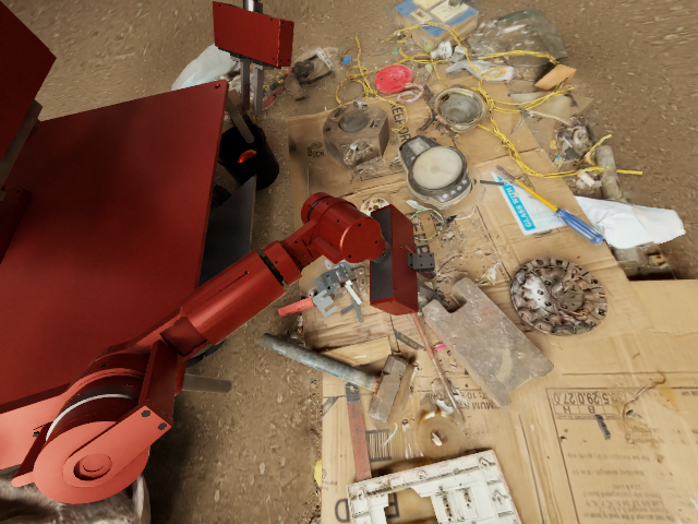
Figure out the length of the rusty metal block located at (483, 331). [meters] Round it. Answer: 0.19 m
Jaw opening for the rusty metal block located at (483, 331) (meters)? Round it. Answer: 0.11 m
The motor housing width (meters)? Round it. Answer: 0.17 m
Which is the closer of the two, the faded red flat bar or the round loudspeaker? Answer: The faded red flat bar
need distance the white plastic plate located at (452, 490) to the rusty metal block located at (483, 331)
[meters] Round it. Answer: 0.25 m
